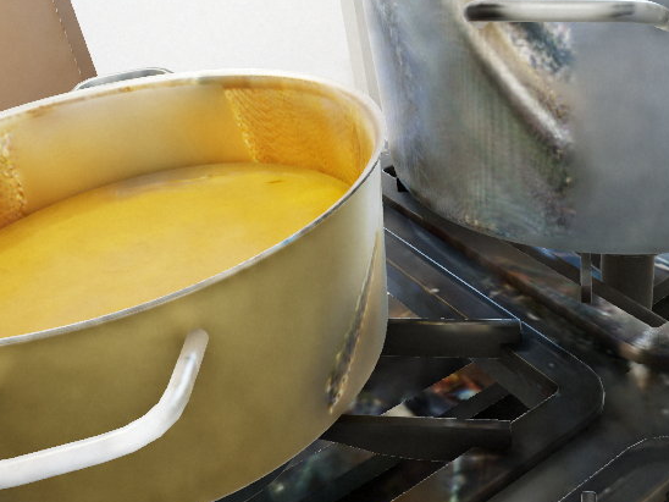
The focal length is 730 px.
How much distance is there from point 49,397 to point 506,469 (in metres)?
0.186

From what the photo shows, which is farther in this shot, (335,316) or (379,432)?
(379,432)

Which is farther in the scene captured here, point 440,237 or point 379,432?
point 440,237

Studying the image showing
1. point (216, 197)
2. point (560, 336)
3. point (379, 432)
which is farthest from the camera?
point (216, 197)

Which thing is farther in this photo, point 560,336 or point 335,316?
point 560,336

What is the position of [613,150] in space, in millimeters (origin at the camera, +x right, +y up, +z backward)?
(148, 53, -369)

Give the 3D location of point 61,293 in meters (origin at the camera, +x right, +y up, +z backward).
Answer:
(-0.130, -0.020, -0.378)

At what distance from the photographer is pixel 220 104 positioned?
46.3 centimetres

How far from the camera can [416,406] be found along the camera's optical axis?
0.524 m

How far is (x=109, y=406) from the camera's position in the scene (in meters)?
0.271

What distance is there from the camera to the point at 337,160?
0.427m

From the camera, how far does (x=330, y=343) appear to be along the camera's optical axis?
0.314 m

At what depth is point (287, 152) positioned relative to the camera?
1.502ft

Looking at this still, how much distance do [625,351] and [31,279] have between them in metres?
0.309

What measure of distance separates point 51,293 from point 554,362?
0.830 ft

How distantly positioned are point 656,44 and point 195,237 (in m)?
0.256

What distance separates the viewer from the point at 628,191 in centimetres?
37.9

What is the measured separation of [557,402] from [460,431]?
53 millimetres

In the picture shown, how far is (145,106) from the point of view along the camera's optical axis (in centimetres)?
46.8

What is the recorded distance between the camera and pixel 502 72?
0.376 meters

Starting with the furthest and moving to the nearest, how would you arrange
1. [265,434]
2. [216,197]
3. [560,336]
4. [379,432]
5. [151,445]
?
[216,197] > [560,336] > [379,432] > [265,434] > [151,445]

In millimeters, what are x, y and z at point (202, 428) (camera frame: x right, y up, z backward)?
(-49, -67, -290)

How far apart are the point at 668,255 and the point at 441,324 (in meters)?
0.327
